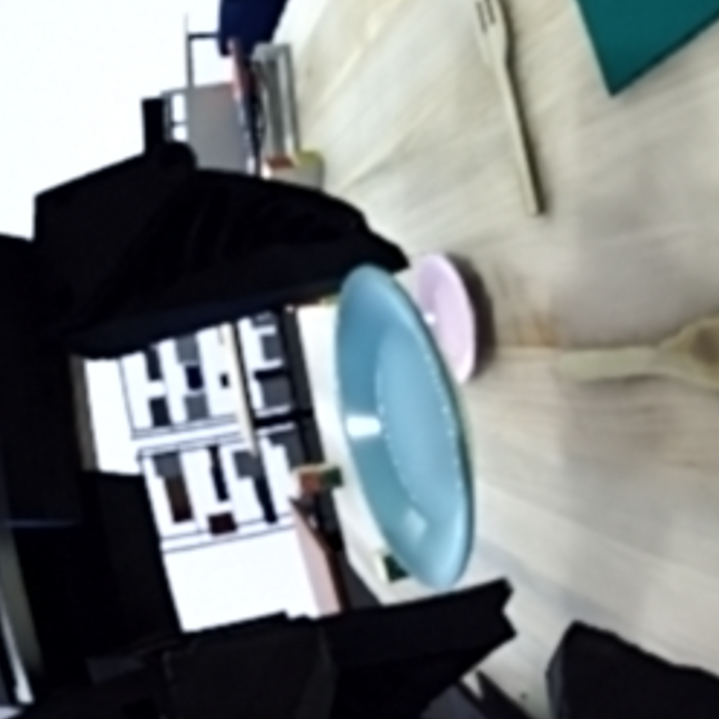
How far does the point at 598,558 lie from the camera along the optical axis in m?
0.269

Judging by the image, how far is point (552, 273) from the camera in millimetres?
257

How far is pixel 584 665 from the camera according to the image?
3.14 inches

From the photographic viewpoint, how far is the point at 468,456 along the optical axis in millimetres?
108

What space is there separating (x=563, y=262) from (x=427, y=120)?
15.0 centimetres

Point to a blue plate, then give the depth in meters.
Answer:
(398, 450), 0.163 meters

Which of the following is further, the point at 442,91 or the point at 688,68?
the point at 442,91

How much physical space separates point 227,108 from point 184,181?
0.671 meters

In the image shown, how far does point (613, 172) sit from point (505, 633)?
0.540 feet

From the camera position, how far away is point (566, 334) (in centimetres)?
25.6

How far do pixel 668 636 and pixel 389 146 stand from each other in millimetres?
351

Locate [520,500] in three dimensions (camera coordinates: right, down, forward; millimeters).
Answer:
(88, 83, 333)

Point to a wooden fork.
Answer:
[497,27]

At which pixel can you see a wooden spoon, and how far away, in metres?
[708, 343], 0.174 metres

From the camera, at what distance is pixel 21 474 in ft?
0.416

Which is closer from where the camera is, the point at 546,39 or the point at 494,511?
the point at 546,39

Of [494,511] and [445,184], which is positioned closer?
[445,184]

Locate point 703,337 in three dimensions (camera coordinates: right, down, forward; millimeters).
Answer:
(110, -3, 174)

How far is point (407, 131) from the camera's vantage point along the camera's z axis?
14.78 inches

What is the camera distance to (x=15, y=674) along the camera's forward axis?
0.389ft
